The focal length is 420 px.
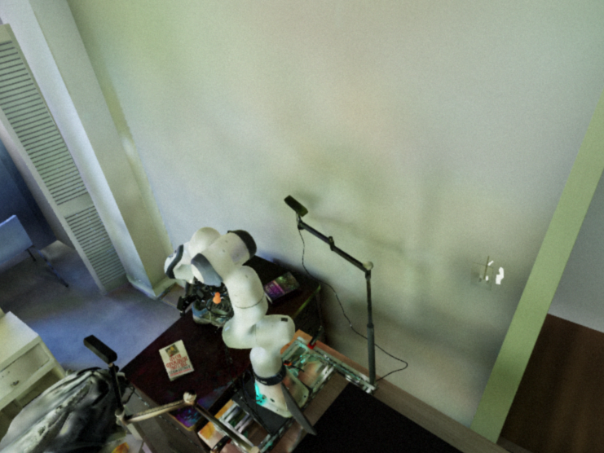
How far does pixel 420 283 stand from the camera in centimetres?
183.4

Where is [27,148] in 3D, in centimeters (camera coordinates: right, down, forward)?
(-176.5, -50.1, 271.2)

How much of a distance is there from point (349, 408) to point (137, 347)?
1947 millimetres

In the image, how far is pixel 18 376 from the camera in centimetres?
220.3

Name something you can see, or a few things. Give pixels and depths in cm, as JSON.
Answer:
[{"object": "paperback", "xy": [284, 283], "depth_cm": 215.1}]

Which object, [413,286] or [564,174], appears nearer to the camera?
[564,174]

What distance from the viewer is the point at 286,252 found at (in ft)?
7.597

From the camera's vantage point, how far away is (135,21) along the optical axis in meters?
2.034

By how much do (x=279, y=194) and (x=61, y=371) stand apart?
1630 millimetres

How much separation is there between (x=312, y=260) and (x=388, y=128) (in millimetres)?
911

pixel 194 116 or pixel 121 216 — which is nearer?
pixel 194 116

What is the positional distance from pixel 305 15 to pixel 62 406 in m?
1.580

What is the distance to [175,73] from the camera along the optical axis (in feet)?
6.772

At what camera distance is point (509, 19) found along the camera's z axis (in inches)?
44.02

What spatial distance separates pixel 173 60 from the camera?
6.638ft

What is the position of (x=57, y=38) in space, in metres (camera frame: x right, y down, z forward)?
(-1.333, -1.025, 2.298)

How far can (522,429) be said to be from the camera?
221.3 cm

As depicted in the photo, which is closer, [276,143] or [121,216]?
[276,143]
